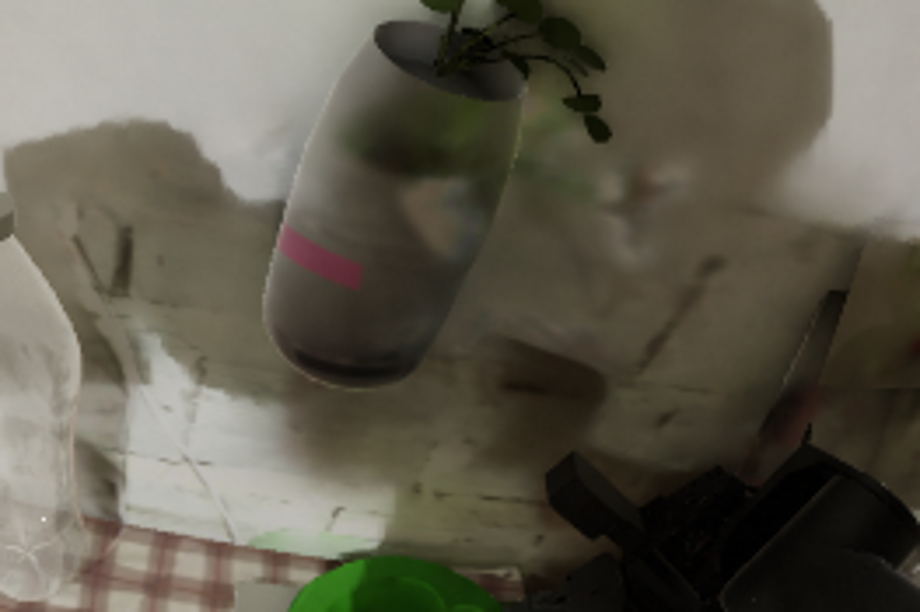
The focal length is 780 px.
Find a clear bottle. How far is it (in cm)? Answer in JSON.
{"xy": [1, 347], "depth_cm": 37.5}
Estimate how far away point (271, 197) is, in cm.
45.4
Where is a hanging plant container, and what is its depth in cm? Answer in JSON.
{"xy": [435, 110], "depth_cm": 33.2}
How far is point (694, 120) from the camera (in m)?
0.458
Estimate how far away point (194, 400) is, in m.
0.542
